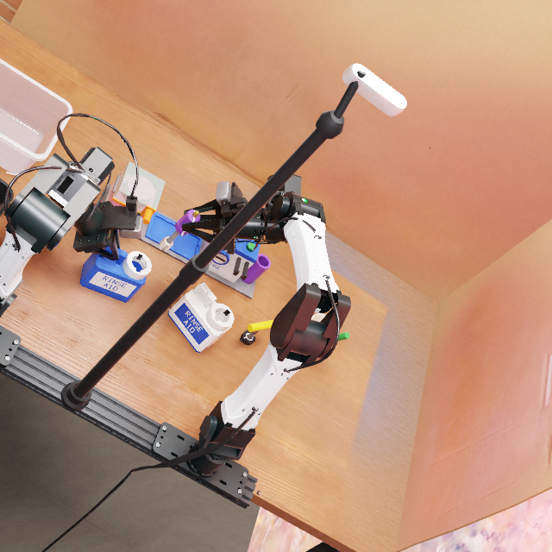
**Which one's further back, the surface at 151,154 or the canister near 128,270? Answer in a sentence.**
Between the surface at 151,154 and the canister near 128,270, the object deeper in the scene is the surface at 151,154.

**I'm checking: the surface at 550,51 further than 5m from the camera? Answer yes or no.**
No

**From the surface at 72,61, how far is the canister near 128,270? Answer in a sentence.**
The straight-line distance between the surface at 72,61 and the canister near 128,270 is 0.60m.

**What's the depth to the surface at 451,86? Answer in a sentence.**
The distance between the lens and the surface at 451,86 is 2.21m.

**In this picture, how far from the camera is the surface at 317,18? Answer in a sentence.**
Judging by eye, the surface at 317,18 is 2.17m from the camera.

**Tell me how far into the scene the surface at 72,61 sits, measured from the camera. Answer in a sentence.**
The z-distance from the camera to the surface at 72,61 is 2.40m.

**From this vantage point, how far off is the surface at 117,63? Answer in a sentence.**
The distance between the lens and the surface at 117,63 is 2.37m.

